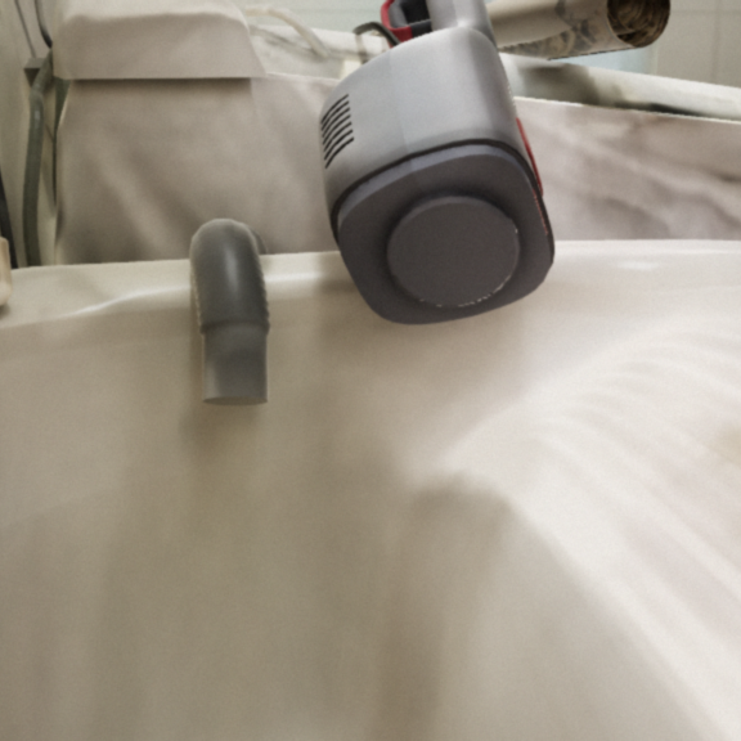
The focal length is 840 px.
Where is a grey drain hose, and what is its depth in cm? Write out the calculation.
Position in the image: (227, 380)
Edges: (198, 313), (268, 310)
Size in pixels = sqrt((268 - 198)^2 + (313 - 310)^2) = 70 px
Physical size: about 3.2 cm
Distance = focal length * physical size / size in pixels = 840 * 3.2 / 70 = 38.4 cm
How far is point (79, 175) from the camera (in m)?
0.487
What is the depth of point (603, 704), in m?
0.264
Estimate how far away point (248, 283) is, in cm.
38.8
